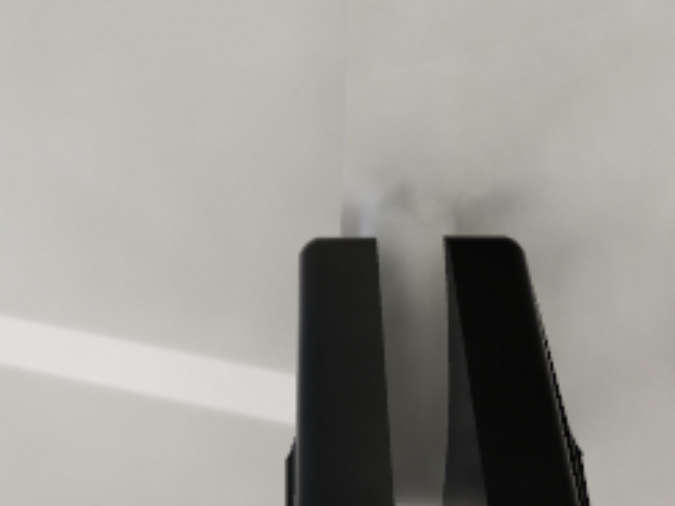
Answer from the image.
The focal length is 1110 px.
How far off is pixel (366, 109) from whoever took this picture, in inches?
3.8

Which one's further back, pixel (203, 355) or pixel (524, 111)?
pixel (203, 355)

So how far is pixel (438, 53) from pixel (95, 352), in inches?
4.1

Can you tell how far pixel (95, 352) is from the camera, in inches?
7.2

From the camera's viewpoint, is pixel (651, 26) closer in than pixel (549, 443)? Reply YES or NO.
NO

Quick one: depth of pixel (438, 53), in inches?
3.8

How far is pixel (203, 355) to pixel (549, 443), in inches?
4.3

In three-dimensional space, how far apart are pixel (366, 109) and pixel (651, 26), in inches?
1.1

